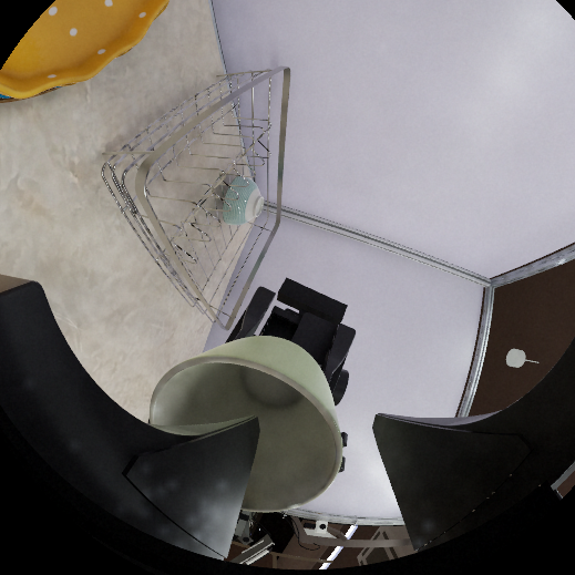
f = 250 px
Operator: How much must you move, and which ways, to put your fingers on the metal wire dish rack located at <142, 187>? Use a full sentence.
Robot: The fingertips need to go 122 millimeters to the left, 118 millimeters up and 68 millimeters forward.
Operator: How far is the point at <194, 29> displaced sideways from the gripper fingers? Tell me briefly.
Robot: Roughly 153 millimeters to the left.
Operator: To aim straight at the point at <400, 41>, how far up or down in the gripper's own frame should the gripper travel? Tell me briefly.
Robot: The point at <400, 41> is 355 millimeters up.
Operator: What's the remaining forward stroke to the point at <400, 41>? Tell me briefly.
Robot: That'd be 212 millimeters.
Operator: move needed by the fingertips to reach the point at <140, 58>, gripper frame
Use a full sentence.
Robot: I'd say 184 millimeters to the left, 276 millimeters up and 115 millimeters forward.
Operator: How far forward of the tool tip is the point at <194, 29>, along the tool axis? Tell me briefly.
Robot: Around 173 millimeters to go.
